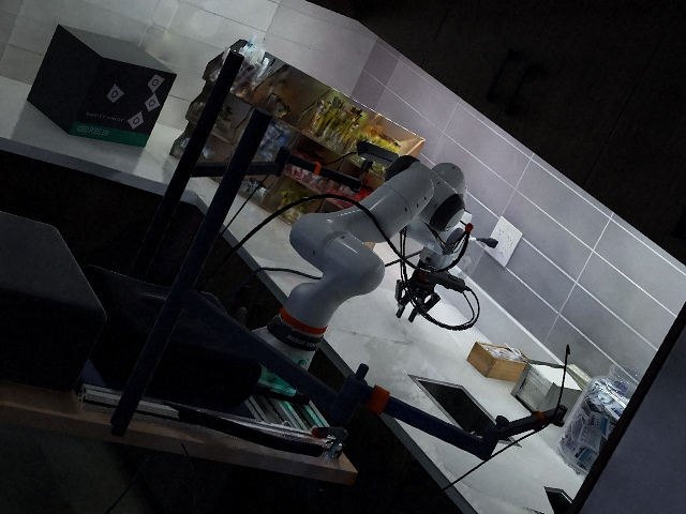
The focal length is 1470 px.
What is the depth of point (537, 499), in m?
3.363
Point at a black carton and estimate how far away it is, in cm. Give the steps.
Pixel: (131, 80)
Opposite edges: (41, 63), (159, 112)
Size in the image = √((159 − 41)² + (112 − 63)²) = 128 px
True size ≈ 37.3 cm
Depth = focal length × true size ÷ size in the image = 1470 × 37.3 ÷ 128 = 428.4 cm
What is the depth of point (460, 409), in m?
3.809
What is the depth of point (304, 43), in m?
4.978
